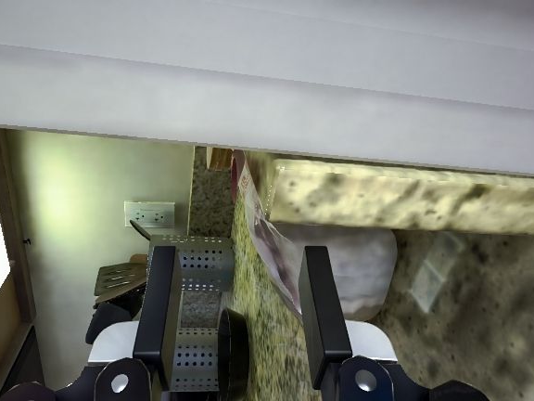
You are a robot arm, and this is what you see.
Question: Do we move right or left to line up with the surface at (509, 149)?
Answer: right

Question: By how much should the gripper move forward to bring its tips level with the surface at (509, 149), in centimetres? Number only.
Answer: 1.0

